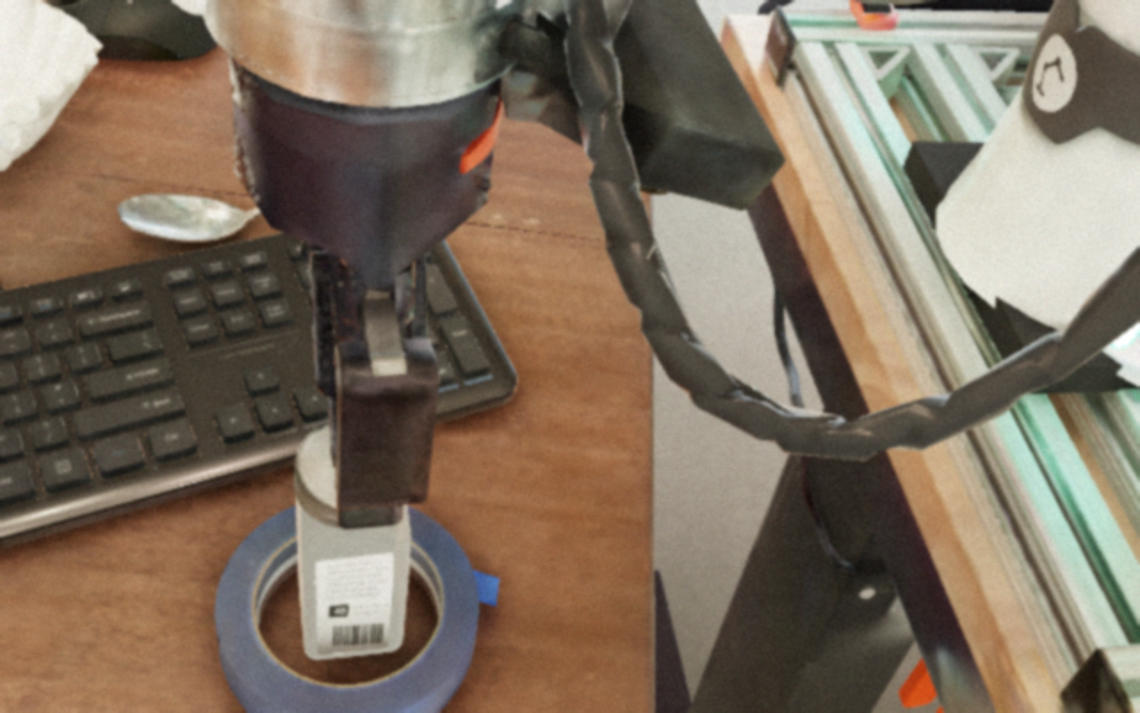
> Report the longest visible dimension of the silver spoon at (221, 223). Reply in plain English.
It measures roughly 6.7 cm.
> Can you tell how far the silver spoon at (221, 223) is from the camera? Reply in plain English.
Approximately 70.5 cm.
